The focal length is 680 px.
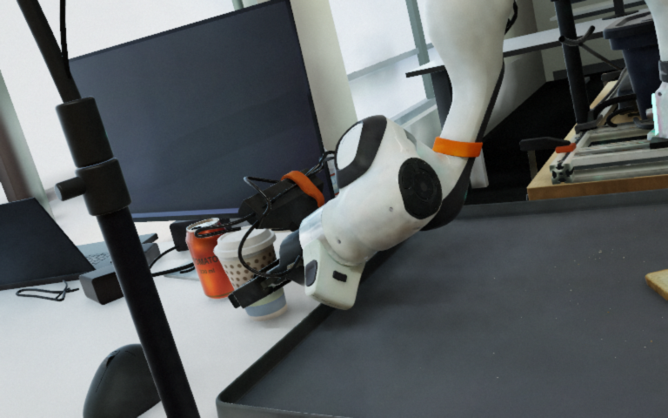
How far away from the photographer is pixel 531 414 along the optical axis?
59.7 centimetres

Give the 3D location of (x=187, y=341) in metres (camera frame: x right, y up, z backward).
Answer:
(-0.208, -0.188, -0.967)

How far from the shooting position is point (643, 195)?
1025 mm

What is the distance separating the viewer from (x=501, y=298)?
0.839 metres

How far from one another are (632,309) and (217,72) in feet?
2.263

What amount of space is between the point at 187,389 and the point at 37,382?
516 millimetres

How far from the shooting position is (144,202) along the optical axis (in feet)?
4.207

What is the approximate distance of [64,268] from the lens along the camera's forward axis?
1.442 meters

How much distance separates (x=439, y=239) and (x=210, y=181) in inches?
15.75

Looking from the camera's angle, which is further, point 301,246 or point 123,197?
point 301,246

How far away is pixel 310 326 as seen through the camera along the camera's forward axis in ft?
2.890

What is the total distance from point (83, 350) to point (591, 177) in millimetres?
936

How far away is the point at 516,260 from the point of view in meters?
0.941

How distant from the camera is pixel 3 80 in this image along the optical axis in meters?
2.028

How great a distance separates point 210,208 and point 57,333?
32.8 centimetres

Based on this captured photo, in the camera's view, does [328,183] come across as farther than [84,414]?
Yes

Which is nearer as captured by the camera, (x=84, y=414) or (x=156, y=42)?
(x=84, y=414)

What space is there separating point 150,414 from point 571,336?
47.7cm

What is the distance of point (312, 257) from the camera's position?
830mm

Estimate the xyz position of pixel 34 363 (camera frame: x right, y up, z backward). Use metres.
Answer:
(-0.456, -0.235, -1.036)

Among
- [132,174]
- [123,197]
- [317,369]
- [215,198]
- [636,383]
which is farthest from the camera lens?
[132,174]

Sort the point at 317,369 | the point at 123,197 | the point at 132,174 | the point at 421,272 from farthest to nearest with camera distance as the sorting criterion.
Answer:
the point at 132,174
the point at 421,272
the point at 317,369
the point at 123,197

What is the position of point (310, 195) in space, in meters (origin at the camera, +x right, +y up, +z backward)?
(-0.030, 0.018, -0.894)
